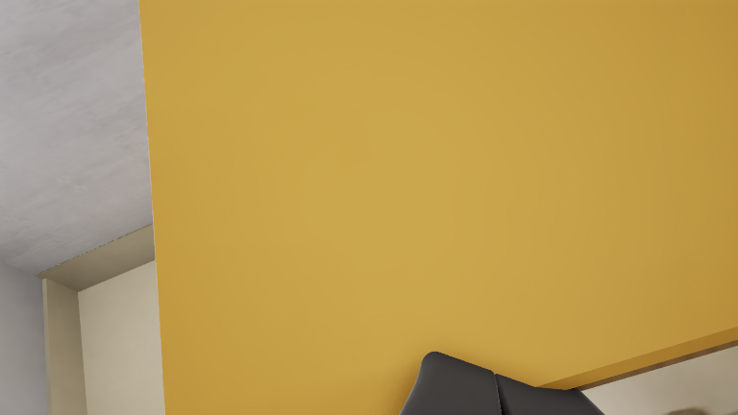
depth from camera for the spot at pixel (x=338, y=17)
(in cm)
11.0 cm
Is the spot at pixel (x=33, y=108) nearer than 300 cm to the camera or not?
yes
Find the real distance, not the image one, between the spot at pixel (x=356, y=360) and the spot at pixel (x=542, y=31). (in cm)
4.4 cm
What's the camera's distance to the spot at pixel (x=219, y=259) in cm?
10.5 cm
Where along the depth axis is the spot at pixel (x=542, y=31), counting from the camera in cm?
9.5 cm
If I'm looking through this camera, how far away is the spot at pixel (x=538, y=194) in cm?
8.8 cm
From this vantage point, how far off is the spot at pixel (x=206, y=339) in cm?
10.2 cm
